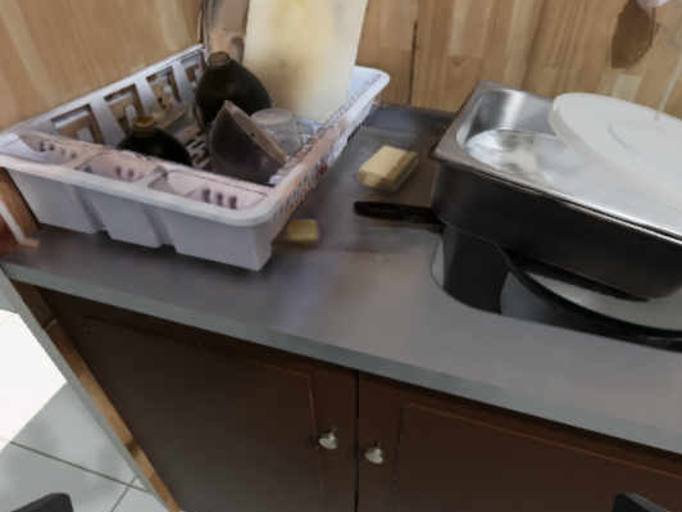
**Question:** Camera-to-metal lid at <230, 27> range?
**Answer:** Its depth is about 86.3 cm.

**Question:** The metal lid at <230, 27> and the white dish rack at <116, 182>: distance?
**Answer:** The distance is about 48.7 cm.

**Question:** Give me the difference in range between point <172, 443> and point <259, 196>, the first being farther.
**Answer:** Roughly 31.5 cm.

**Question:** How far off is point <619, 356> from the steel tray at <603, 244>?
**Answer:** approx 12.0 cm

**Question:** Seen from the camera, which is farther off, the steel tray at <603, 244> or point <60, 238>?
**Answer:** It's point <60, 238>.

